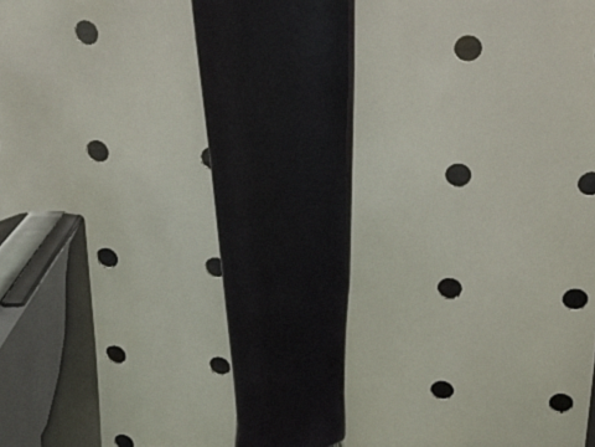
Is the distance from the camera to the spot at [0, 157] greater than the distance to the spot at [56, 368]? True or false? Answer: true
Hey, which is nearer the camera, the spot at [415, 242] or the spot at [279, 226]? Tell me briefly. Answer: Going with the spot at [279, 226].
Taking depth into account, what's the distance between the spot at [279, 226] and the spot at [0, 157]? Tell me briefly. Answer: Straight line: 12.8 centimeters.
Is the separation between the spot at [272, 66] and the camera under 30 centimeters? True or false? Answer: true
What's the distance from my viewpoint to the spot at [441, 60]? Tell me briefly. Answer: Maybe 20.4 centimeters.
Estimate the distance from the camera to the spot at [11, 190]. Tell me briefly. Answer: 23.7 centimeters, roughly.
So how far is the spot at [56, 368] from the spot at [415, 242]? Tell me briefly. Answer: Estimated: 15.7 centimeters.
